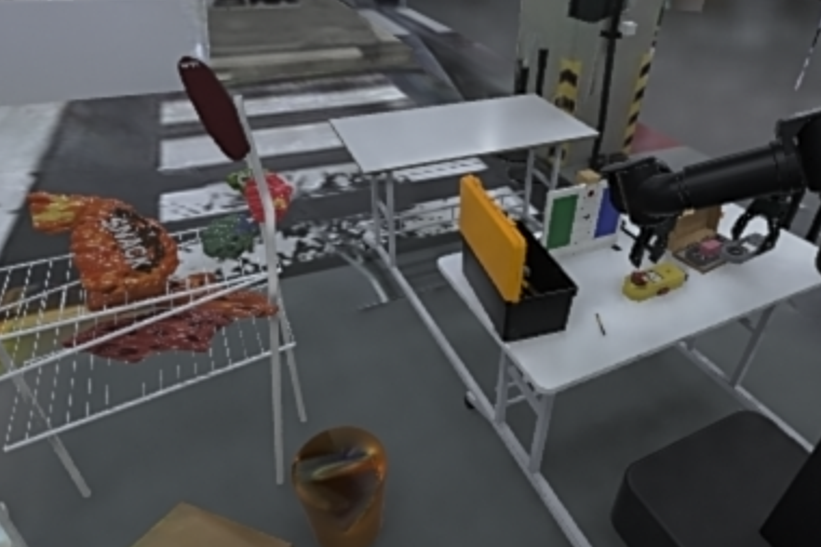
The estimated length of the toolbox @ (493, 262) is 0.4 meters.
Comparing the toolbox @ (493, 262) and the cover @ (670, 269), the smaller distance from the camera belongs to the toolbox.
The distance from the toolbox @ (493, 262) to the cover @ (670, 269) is 0.6 meters.
